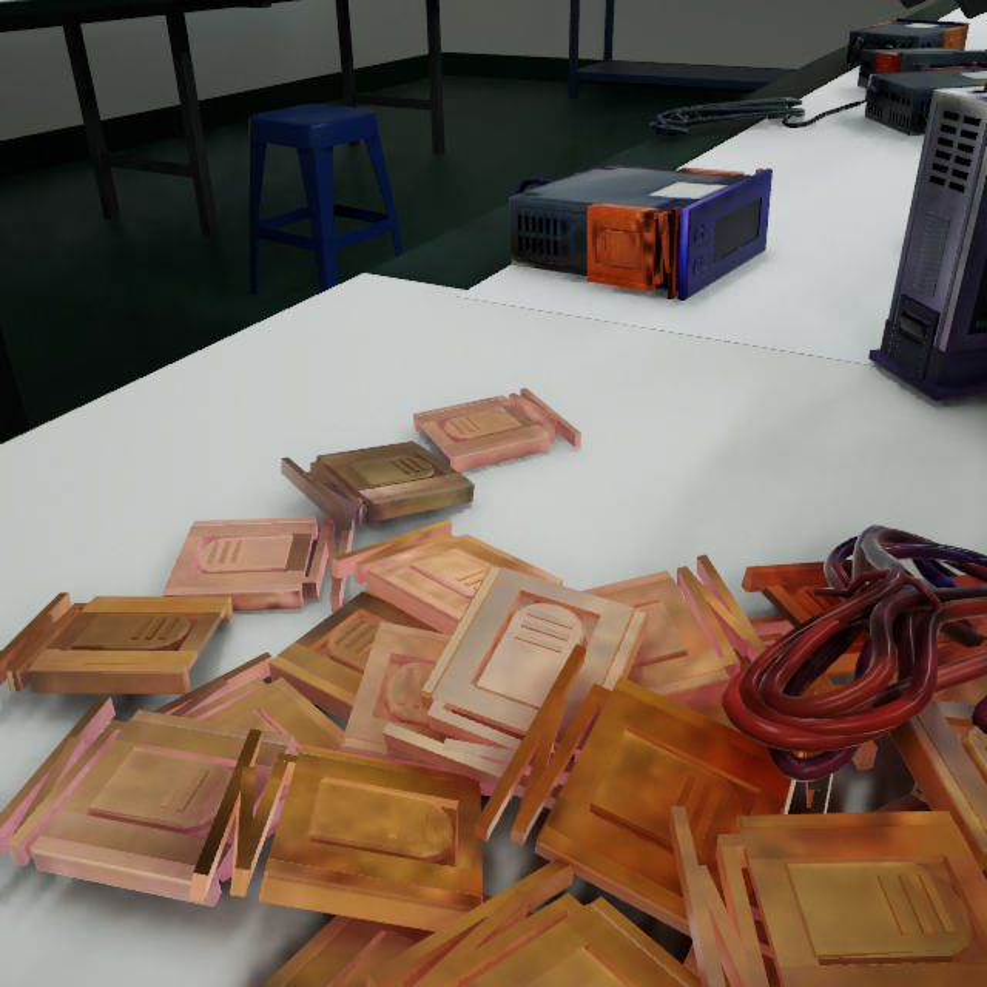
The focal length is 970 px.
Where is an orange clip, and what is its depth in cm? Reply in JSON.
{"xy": [400, 861], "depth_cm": 12.8}
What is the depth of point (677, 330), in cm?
33.2
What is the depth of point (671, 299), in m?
0.359
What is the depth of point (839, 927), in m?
0.112
